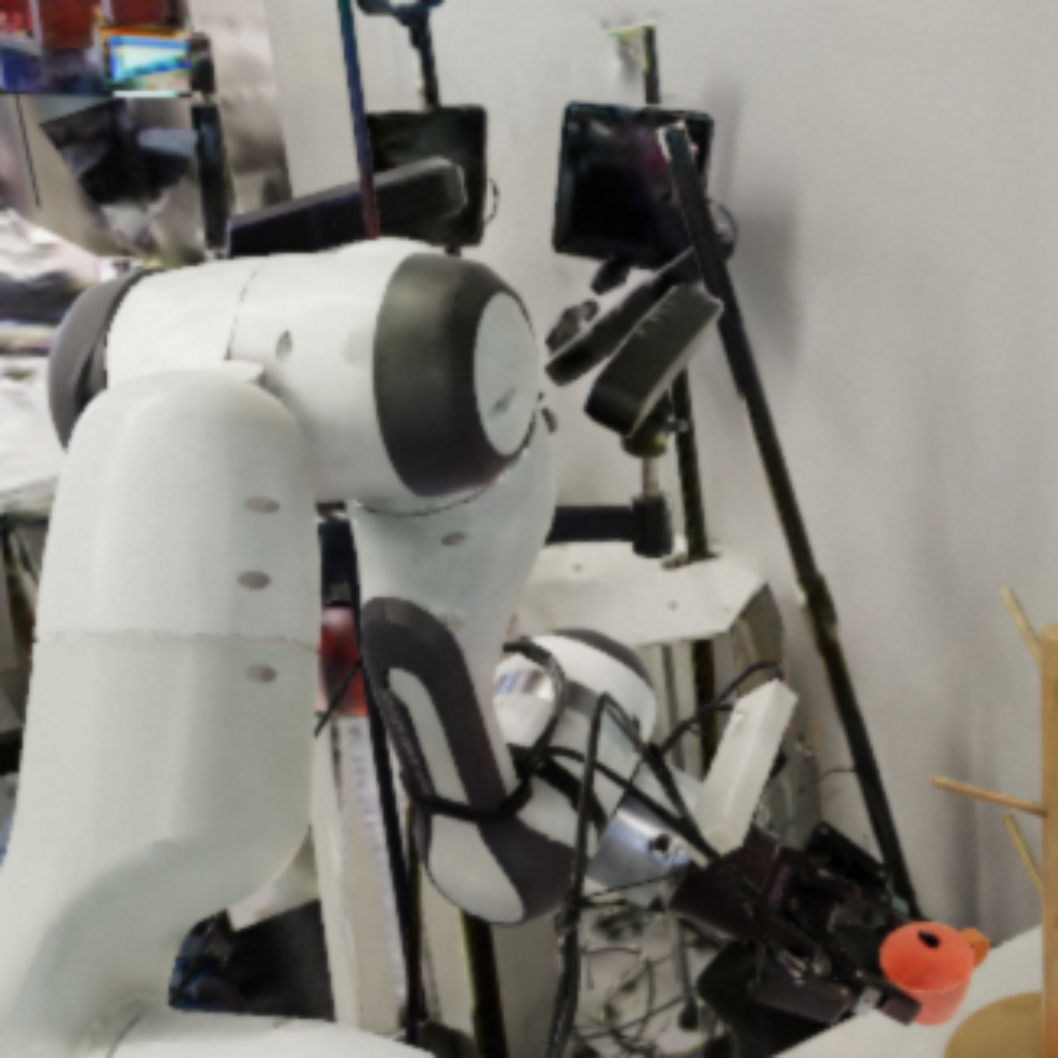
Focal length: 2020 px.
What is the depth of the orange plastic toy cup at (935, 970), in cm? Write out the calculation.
Actual size ≈ 6.2 cm
Edge pixels: (883, 943), (966, 986)
Size in the image = √((966 - 883)² + (986 - 943)²) = 93 px
Distance from the camera = focal length · actual size / size in the image = 2020 · 6.2 / 93 = 134.7 cm
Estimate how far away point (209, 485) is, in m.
0.756
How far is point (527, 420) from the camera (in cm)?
86.1
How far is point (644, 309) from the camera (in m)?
2.144
